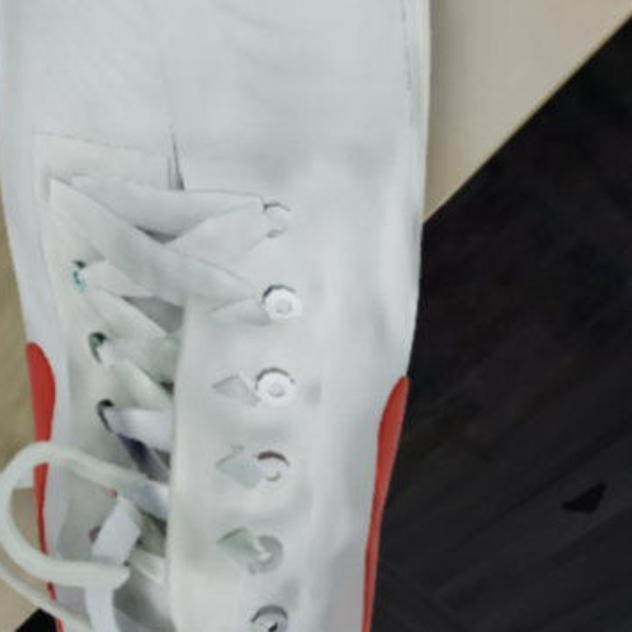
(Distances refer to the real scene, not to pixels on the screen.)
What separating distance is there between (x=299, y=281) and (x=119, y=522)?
0.044 m

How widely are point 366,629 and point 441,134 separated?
9.1 centimetres

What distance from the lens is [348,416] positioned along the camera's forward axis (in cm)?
10.1

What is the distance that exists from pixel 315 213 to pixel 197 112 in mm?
22

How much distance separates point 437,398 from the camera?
3.793ft

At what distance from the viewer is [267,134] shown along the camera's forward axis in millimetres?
98

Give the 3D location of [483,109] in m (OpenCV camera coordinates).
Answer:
(0.029, -0.037, 0.134)

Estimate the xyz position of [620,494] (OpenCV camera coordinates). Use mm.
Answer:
(463, 276, 1170)

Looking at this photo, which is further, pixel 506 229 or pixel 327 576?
pixel 506 229

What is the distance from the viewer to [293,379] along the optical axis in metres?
0.095

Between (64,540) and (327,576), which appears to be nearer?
(327,576)

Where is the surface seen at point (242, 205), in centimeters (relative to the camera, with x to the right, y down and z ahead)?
(-1.0, -1.5, 9.7)

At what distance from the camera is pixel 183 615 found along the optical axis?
0.095 metres

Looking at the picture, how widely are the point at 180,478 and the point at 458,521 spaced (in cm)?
123.0

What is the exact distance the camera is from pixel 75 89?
106mm

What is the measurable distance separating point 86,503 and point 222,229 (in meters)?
0.059

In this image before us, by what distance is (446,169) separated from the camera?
0.457 ft

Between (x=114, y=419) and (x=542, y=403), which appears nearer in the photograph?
(x=114, y=419)

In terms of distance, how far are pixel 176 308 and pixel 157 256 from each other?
12 millimetres

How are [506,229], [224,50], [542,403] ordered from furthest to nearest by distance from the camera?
1. [542,403]
2. [506,229]
3. [224,50]

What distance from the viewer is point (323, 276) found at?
98 millimetres

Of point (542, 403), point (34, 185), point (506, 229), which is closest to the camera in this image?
point (34, 185)

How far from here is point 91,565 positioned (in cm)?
9.5
